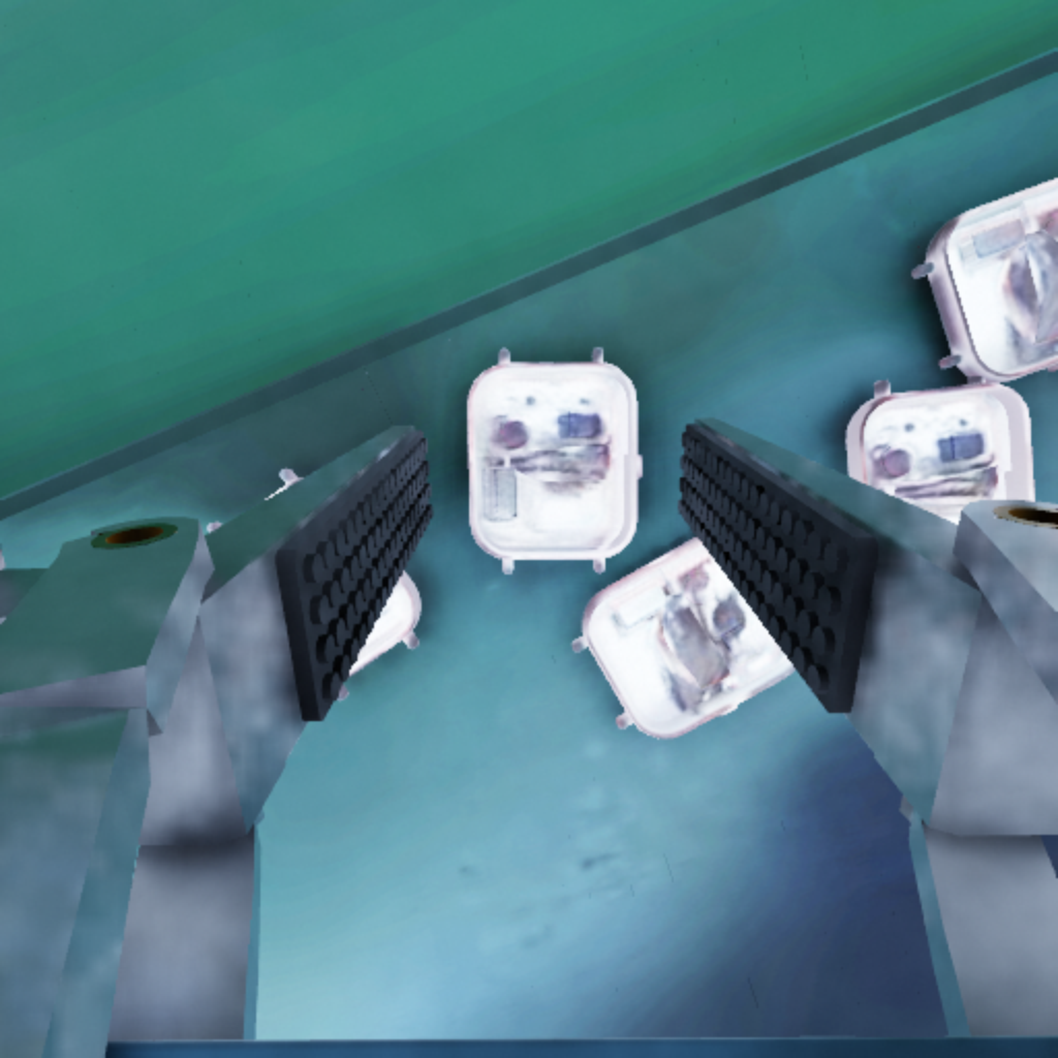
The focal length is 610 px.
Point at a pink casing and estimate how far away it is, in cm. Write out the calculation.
Location: (538, 437)
Endpoints: (553, 364), (557, 559)
Size in pixels = √((557 − 553)² + (559 − 364)²) = 195 px
Real size ≈ 4.6 cm
Distance from the camera = focal length × real size ÷ size in pixels = 610 × 4.6 ÷ 195 = 14.4 cm
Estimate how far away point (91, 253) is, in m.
0.149
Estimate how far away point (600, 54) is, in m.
0.144
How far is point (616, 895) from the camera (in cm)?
15.9
